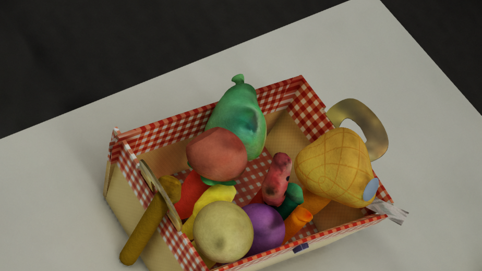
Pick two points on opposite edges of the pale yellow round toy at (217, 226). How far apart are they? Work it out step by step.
Physical span ≈ 6.0 cm
Edge pixels: (204, 206), (239, 259)
Span in the image = √((239 − 204)² + (259 − 206)²) = 64 px
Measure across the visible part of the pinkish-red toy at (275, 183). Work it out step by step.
Physical span ≈ 2.6 cm
Edge pixels: (264, 177), (286, 189)
Span in the image = √((286 − 264)² + (189 − 177)²) = 25 px
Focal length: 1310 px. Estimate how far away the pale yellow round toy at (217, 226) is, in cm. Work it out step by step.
Depth = focal length × physical span / span in the image = 1310 × 6.0 / 64 = 122.8 cm
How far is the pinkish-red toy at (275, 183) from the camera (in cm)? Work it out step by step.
Depth = focal length × physical span / span in the image = 1310 × 2.6 / 25 = 136.2 cm
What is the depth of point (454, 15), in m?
3.027
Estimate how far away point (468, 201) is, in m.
1.570
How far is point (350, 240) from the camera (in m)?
1.464
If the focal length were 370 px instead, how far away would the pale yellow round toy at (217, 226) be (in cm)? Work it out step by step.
Depth = focal length × physical span / span in the image = 370 × 6.0 / 64 = 34.7 cm
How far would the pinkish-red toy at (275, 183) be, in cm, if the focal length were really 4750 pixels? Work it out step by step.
Depth = focal length × physical span / span in the image = 4750 × 2.6 / 25 = 494.0 cm
